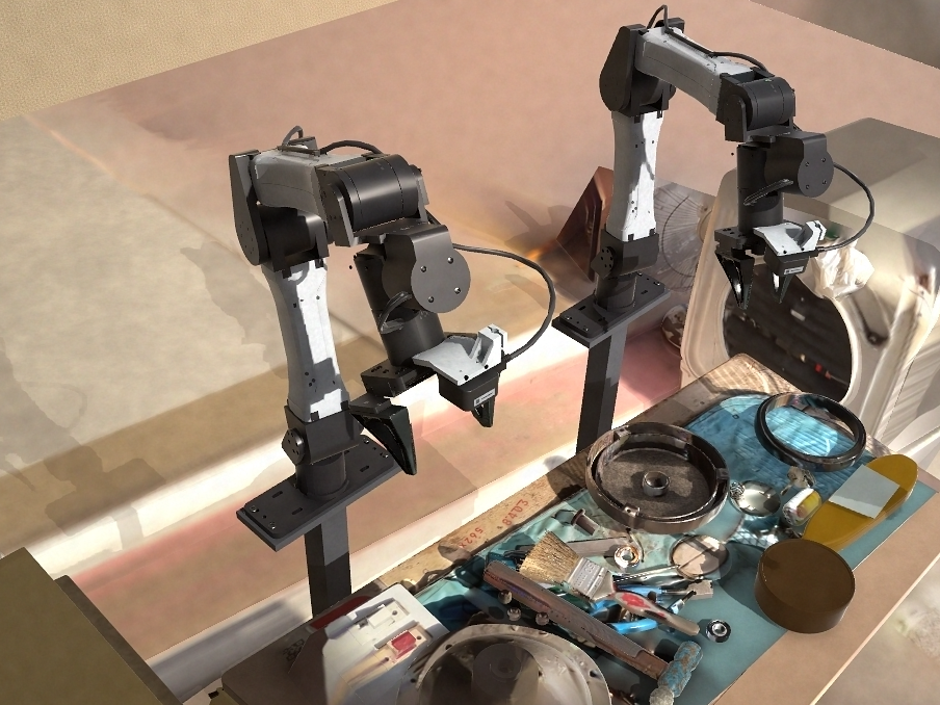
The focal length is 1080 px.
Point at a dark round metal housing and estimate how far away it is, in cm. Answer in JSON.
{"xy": [636, 460], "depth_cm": 146.9}
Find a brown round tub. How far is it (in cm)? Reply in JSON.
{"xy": [786, 586], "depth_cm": 127.9}
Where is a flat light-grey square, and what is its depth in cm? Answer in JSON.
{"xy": [860, 487], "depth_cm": 142.5}
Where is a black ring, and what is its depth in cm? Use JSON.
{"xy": [782, 449], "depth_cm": 150.7}
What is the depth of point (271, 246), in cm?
114.8
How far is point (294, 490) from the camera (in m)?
1.377
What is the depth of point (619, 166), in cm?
157.8
